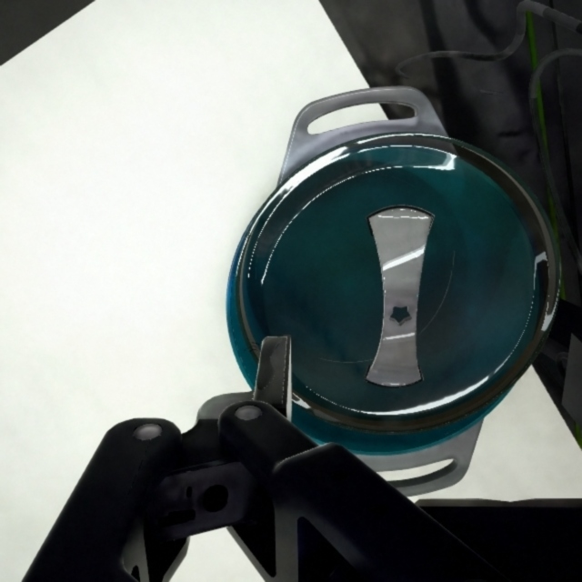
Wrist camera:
Of the spot at x=78, y=536 and the spot at x=544, y=179, which is a longer way from the camera?
Answer:
The spot at x=544, y=179.
How far do you reckon the spot at x=441, y=113 is from the spot at x=147, y=485? Round it.
Answer:
40 in.
What's the additional depth of the spot at x=575, y=158 compared with the spot at x=566, y=436? Round it.
Answer:
29 in.
Estimate the true distance between the spot at x=544, y=179 and the spot at x=566, y=436. Round it.
Answer:
33 in.
